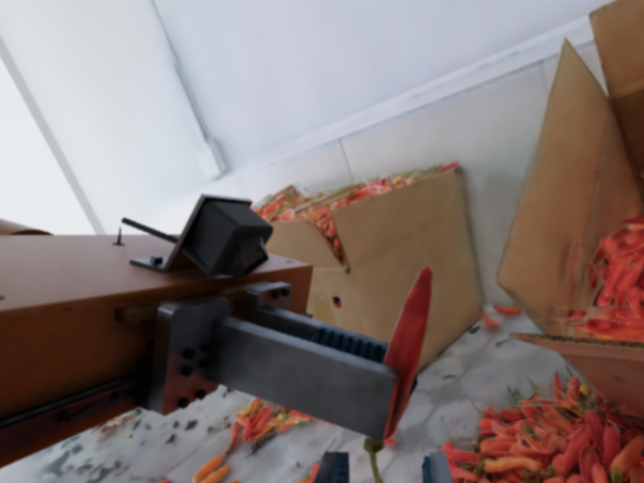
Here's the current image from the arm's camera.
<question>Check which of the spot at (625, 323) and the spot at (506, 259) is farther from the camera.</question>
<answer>the spot at (506, 259)</answer>
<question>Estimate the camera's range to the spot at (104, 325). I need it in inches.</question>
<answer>5.5 inches</answer>
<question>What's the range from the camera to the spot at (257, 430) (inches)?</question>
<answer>22.3 inches</answer>
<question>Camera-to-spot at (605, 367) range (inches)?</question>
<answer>10.6 inches</answer>
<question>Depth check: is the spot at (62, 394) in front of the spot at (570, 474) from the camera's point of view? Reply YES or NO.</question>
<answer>YES</answer>
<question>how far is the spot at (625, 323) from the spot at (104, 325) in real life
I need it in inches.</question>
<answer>10.2 inches</answer>
